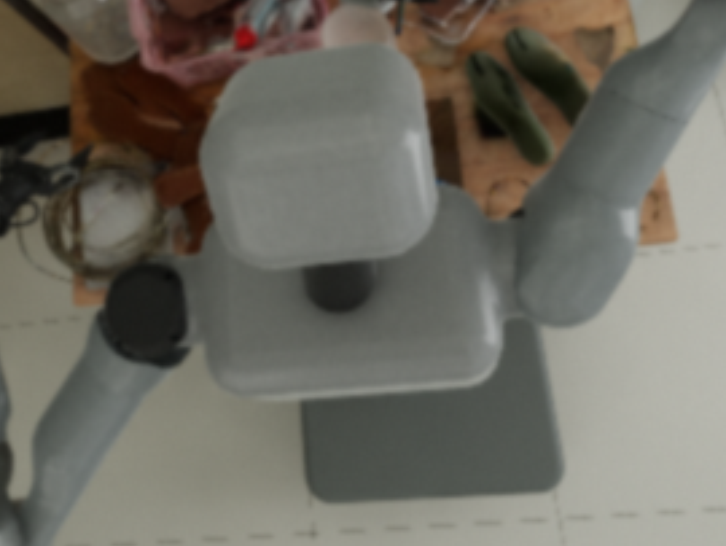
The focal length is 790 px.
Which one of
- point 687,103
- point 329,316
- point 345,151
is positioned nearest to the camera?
point 345,151

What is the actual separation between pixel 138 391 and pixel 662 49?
0.634m

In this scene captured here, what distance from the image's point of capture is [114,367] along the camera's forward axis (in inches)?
33.70

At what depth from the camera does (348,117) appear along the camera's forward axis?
18.25 inches

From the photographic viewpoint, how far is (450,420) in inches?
73.36

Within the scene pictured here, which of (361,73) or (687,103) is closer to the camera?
(361,73)

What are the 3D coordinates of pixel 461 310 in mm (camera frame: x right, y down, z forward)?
(91, 32, 780)

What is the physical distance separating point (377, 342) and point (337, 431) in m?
1.145

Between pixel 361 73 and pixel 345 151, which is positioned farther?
pixel 361 73

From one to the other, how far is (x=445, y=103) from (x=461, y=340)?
2.306 ft

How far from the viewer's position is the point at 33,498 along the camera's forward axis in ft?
3.025

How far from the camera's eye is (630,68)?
72.3 cm

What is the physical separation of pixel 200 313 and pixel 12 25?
1403mm

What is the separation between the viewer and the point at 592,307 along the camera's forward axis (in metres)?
0.802

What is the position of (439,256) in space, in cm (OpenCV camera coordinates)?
(7.3, -1.9, 79.0)

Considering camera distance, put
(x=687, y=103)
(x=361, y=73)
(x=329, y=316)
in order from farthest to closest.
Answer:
(x=329, y=316), (x=687, y=103), (x=361, y=73)

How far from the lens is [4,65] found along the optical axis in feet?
6.767

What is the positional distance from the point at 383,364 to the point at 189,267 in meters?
0.234

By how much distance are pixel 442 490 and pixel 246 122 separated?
1.496 metres

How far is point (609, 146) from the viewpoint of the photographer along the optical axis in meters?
0.743

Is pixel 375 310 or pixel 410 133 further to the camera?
pixel 375 310

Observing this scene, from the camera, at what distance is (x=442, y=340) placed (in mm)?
778

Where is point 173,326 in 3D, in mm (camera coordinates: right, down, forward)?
(-200, 55, 834)
